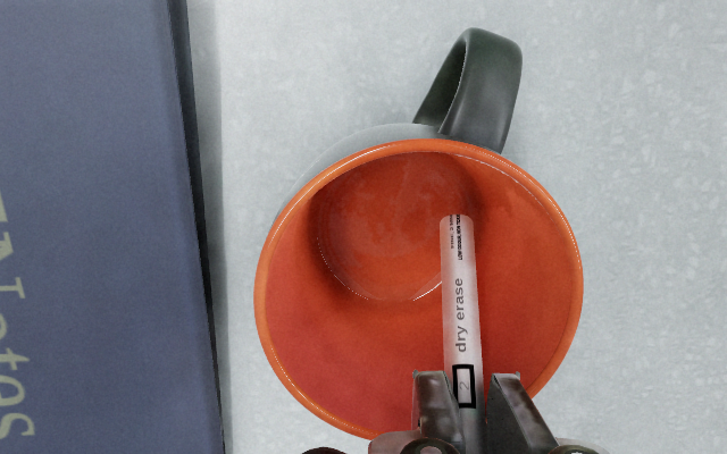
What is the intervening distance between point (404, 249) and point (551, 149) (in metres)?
0.069

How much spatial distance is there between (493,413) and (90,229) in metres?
0.153

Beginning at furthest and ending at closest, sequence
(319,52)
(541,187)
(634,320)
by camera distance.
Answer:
(634,320) > (319,52) > (541,187)

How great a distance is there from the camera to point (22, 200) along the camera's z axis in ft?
0.722

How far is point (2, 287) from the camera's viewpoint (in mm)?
234

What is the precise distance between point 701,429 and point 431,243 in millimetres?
158

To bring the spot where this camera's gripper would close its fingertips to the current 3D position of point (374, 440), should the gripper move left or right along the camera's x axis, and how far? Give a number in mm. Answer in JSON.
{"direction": "left", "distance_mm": 24}

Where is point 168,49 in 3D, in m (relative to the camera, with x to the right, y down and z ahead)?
(-0.061, -0.056, 0.202)

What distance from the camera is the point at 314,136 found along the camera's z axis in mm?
243

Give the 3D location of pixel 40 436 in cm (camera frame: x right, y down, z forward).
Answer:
(-13.2, 8.6, 26.2)

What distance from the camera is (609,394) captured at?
28.1cm

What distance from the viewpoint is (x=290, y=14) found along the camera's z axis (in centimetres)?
23.0

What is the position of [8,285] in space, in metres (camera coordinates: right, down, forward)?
(-0.129, 0.021, 0.233)

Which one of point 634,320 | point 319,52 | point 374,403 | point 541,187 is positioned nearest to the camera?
point 541,187

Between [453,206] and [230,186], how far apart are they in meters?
0.086

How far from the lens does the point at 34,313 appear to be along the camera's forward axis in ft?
0.783

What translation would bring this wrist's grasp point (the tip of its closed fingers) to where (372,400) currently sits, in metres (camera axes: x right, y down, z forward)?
(-0.023, 0.005, 0.029)

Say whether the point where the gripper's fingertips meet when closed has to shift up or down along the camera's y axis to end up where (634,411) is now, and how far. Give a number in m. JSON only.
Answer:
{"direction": "down", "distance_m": 0.034}

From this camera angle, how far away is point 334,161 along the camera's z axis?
0.162 metres

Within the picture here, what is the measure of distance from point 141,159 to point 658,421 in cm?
24.4

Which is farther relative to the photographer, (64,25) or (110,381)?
(110,381)

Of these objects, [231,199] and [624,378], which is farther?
[624,378]

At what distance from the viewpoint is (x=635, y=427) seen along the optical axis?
287 millimetres

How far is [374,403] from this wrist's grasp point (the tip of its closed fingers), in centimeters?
3.6

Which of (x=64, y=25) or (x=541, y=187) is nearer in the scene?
(x=541, y=187)

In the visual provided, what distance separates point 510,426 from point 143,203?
5.70 inches

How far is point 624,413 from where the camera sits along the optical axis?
28.5 centimetres
